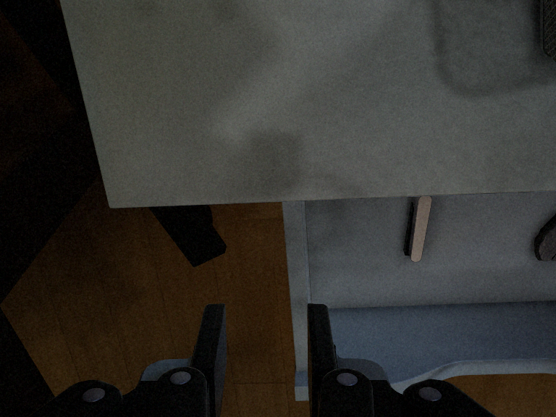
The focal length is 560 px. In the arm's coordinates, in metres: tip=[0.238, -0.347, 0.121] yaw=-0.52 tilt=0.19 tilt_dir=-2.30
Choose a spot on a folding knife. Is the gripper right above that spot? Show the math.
Folding knife: at (415, 242)
Spot straight below the gripper: (280, 173)
Gap right in the image ≈ 0.102 m
Gap up in the image ≈ -0.118 m
Image right, in the arm's axes = (cos(yaw), sin(yaw)) = (cos(-0.52), sin(-0.52)) = (0.868, -0.497)
Image up, in the arm's axes = (-sin(yaw), cos(yaw)) = (0.497, 0.868)
Move = gap right × image right + gap up × image up = 0.102 × (0.868, -0.497) + (-0.118) × (0.497, 0.868) = (0.030, -0.153) m
Target = tip + move = (0.238, -0.347) + (0.030, -0.153) = (0.268, -0.500) m
Distance to move = √(0.030² + (-0.153)²) = 0.156 m
Lined up (within 0.02 m)? 0.156 ≥ 0.02, so no
